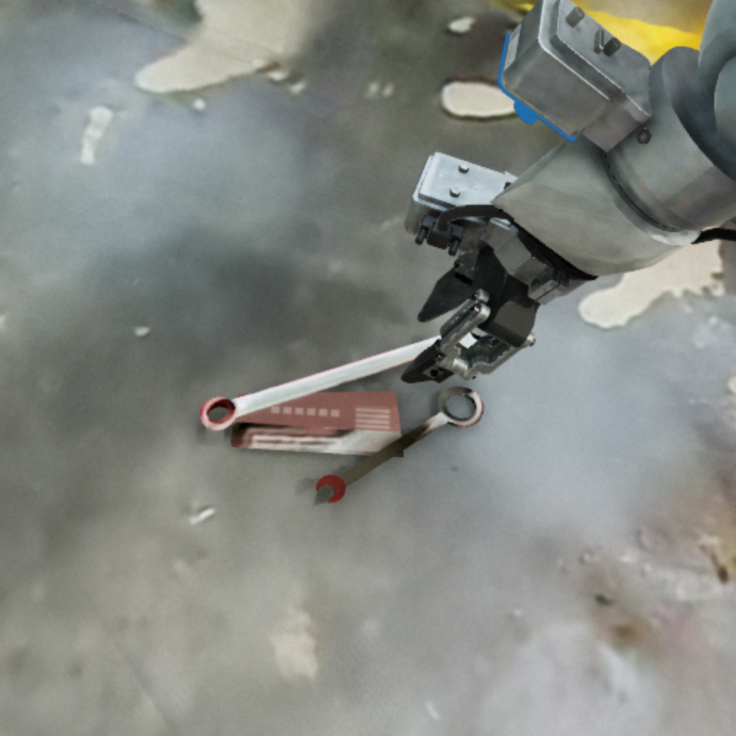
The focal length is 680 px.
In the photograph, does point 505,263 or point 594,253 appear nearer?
point 594,253

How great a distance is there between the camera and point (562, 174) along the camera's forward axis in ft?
0.985

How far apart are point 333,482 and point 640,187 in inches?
9.65

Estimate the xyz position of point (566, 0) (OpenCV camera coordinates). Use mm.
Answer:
(81, -149, 275)

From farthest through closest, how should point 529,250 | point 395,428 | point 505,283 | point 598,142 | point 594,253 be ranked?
point 395,428 > point 505,283 > point 529,250 > point 594,253 > point 598,142

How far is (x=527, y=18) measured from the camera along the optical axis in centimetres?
28.3

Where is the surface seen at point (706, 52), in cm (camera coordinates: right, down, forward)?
(12.7, -11.8, 25.4)

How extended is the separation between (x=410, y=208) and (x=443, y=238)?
2.7 cm

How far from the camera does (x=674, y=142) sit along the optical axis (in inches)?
10.64

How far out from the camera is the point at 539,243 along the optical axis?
1.121 ft

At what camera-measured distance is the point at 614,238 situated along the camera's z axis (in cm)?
30.8

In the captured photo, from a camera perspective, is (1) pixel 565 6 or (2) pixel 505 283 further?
(2) pixel 505 283

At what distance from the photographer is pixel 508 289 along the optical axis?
1.216 ft

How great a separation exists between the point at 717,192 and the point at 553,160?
0.069 metres

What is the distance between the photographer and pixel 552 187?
11.80 inches

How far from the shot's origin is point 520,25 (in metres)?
0.286

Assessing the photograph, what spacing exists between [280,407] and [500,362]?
157mm
